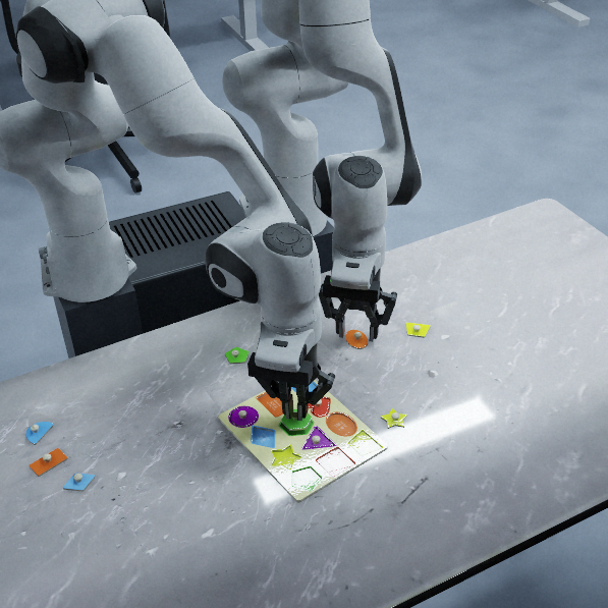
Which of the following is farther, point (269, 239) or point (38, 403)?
point (38, 403)

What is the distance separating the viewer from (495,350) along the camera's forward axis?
159.2cm

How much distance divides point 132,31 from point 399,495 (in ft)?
2.492

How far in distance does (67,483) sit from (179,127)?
0.569 meters

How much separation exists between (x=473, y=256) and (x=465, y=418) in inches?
17.98

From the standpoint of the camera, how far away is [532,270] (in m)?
1.774

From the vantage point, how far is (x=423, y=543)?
4.184 ft

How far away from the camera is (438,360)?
1576 mm

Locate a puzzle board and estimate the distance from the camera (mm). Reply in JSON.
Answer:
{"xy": [277, 443], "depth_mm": 1421}

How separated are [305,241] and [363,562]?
455mm

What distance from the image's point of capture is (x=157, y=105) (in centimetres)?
119.6

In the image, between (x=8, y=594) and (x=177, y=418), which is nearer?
(x=8, y=594)

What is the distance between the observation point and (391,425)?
1451mm

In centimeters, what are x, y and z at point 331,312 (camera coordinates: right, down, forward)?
(4.9, 1.4, 158.5)

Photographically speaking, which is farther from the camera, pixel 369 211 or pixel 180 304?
pixel 180 304

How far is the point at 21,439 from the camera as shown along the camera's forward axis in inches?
56.92

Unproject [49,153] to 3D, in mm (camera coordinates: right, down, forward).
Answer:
(-431, -255, 1524)

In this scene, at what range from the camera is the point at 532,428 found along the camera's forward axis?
4.741 ft
